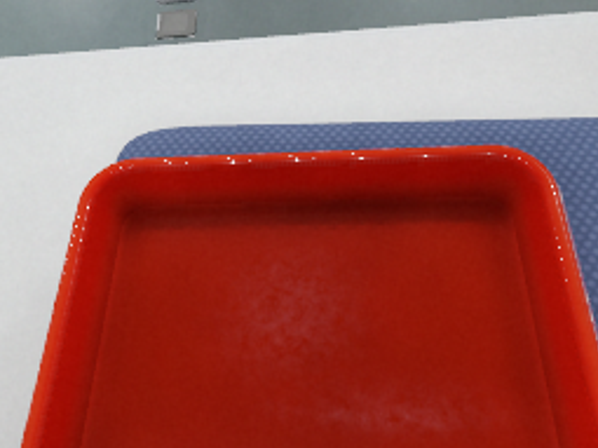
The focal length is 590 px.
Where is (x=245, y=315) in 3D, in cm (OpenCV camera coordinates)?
(-3.0, 4.7, 31.0)

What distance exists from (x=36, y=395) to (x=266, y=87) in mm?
263

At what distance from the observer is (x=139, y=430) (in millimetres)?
285

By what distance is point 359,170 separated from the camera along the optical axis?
32.5 centimetres

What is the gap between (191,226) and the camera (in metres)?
0.338

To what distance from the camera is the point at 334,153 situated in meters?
0.322

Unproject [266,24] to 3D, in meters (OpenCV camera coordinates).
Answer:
(-0.095, -0.524, 1.526)

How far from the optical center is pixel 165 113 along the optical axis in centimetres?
43.0

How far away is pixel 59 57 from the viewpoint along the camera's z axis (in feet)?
1.534

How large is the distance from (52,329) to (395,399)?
0.167 metres

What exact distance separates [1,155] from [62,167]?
51 mm

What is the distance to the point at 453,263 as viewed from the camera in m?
0.317

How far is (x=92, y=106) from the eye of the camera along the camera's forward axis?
0.439 metres

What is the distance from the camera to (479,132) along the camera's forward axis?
0.360 metres

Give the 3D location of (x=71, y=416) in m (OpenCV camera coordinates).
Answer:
(-0.109, 0.090, 0.279)
